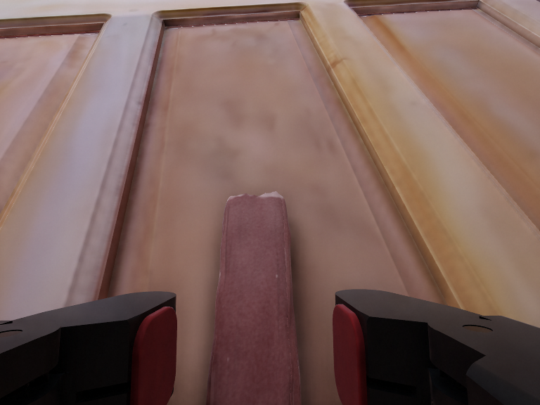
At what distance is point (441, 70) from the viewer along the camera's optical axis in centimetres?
31.4

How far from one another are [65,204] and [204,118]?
130mm

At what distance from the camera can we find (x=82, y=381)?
0.263ft

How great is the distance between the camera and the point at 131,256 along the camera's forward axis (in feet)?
0.605

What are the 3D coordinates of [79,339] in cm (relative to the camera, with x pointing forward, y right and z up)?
(8.1, -5.3, -3.8)

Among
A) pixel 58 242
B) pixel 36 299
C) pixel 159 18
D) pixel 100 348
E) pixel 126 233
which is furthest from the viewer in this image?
pixel 159 18

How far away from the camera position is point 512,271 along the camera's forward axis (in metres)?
0.160

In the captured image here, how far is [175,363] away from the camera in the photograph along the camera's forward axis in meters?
0.113

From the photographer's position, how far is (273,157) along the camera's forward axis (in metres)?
0.232

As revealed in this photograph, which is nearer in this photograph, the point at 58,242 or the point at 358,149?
the point at 58,242

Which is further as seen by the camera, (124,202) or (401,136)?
(401,136)

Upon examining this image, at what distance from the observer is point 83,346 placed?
0.081 m

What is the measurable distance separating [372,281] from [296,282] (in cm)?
4.3

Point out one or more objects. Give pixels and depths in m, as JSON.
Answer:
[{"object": "red sanding block", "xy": [247, 358], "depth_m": 0.123}]

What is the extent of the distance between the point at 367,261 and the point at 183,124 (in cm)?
19.0

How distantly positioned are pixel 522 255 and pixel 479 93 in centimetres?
19.3

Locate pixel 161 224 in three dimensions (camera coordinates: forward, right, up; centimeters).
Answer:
(19.3, -7.2, -1.5)

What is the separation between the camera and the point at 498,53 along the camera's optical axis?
337 mm
